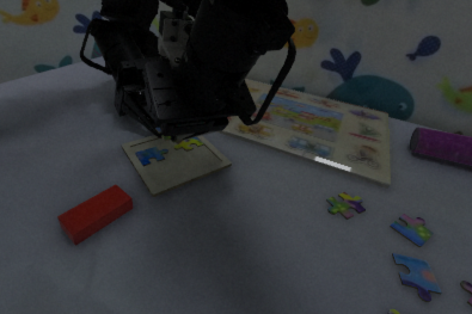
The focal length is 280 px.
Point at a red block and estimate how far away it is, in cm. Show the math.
Position in the image: (99, 208)
Opposite edges: (88, 199), (105, 226)
Apparent size = √((105 − 88)² + (226 − 199)²) = 32 px
Actual size ≈ 3.2 cm
Depth = focal length × actual size / apparent size = 280 × 3.2 / 32 = 28.0 cm
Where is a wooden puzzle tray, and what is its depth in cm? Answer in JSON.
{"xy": [163, 176], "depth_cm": 33.0}
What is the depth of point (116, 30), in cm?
43.4
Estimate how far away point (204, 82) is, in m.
0.219
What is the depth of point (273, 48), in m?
0.178
